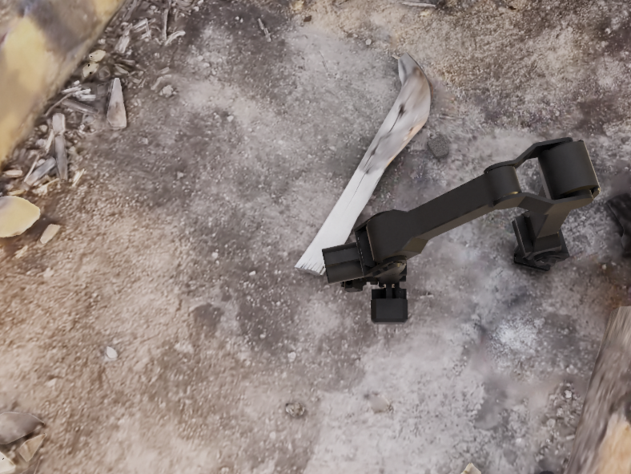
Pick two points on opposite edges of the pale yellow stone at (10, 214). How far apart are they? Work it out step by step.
Actual span ≈ 8.3 cm
Endpoints: (10, 195), (10, 236)
Apparent span = 236 − 195 = 41 px
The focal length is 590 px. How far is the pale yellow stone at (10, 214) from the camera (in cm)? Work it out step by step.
Depth = focal length × actual span ÷ apparent span = 590 × 8.3 ÷ 41 = 119.4 cm
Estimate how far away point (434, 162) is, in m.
1.17
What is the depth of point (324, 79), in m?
1.25
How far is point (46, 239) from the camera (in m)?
1.21
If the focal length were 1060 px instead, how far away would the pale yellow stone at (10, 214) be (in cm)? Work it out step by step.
Depth = focal length × actual span ÷ apparent span = 1060 × 8.3 ÷ 41 = 214.6 cm
